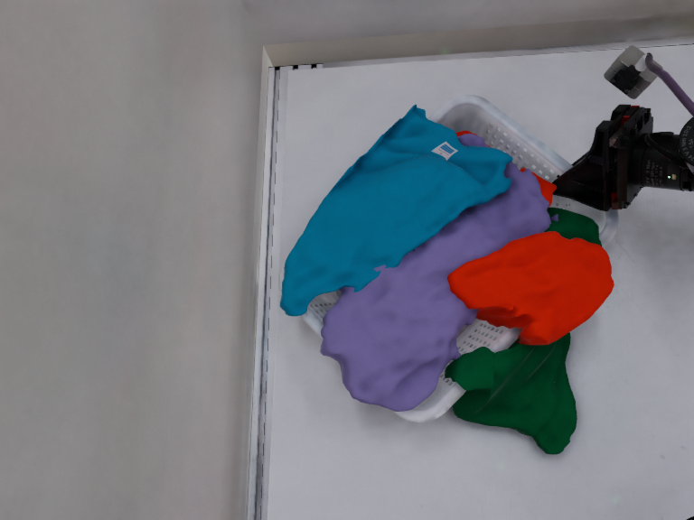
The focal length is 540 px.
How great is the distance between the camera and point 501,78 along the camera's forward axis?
79.5 centimetres

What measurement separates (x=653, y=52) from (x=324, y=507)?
2.550 ft

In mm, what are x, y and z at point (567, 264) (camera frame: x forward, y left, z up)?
(580, -237, -4)

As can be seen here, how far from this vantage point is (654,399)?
0.673 meters

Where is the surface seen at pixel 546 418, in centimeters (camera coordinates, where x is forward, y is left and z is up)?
(65.8, -24.3, -19.3)

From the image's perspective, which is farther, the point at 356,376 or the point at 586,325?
the point at 586,325

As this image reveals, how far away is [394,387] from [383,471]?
0.159 metres

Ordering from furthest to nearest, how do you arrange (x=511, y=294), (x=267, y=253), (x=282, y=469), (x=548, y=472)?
(x=267, y=253), (x=282, y=469), (x=548, y=472), (x=511, y=294)

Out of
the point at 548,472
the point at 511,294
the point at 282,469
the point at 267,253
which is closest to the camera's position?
the point at 511,294

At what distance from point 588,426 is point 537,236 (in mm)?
263

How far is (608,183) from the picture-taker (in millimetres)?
599

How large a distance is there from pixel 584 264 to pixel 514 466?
0.906 ft

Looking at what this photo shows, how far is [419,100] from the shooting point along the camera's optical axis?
2.643 ft

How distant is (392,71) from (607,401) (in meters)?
0.551

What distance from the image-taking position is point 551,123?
0.769 meters

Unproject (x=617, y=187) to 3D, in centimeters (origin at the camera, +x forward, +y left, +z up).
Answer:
(58.3, -29.2, 7.9)

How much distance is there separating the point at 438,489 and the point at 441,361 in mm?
194

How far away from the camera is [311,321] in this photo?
2.140 feet

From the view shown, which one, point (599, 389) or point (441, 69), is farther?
point (441, 69)

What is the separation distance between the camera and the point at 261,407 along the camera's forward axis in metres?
0.760

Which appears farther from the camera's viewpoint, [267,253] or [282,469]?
[267,253]

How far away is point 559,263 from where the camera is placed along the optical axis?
58.2cm

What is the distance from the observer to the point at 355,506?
2.279ft
